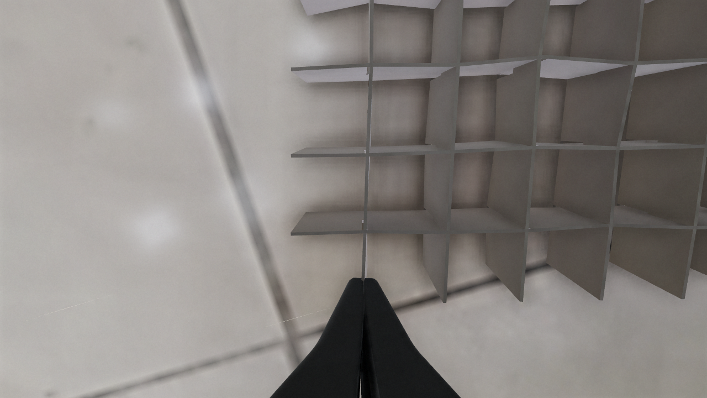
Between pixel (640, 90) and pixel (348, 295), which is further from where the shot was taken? Pixel (640, 90)
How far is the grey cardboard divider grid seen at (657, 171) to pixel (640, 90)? Approx. 2.4 centimetres
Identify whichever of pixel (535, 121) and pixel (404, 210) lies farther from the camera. Pixel (404, 210)
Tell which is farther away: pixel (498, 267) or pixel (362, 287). Pixel (498, 267)
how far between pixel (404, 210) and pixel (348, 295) Approx. 4.3 centimetres
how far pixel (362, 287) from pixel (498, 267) Approx. 4.5 centimetres
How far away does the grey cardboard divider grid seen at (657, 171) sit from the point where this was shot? Approx. 11.0 centimetres
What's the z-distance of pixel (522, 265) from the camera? Approx. 10.1 centimetres
